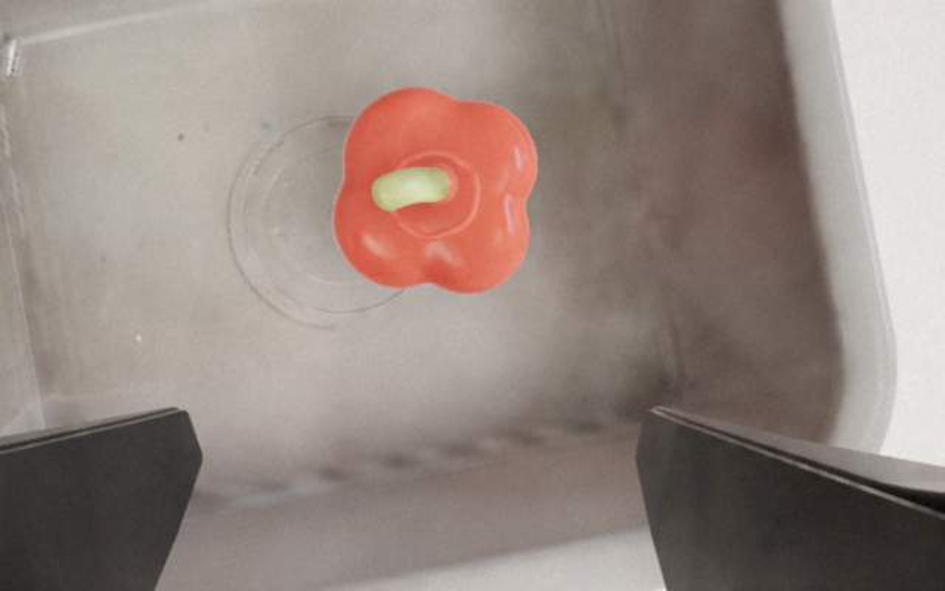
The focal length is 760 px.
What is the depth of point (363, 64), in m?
0.22
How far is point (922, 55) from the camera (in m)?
0.16
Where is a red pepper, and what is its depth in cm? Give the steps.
Position in the image: (458, 192)
Opposite edges: (423, 283), (446, 94)
Size in the image = √((446 − 423)² + (283 − 94)²) = 190 px
Real size ≈ 4.2 cm
Distance = focal length × real size ÷ size in the image = 760 × 4.2 ÷ 190 = 16.8 cm
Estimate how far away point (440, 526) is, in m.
0.18
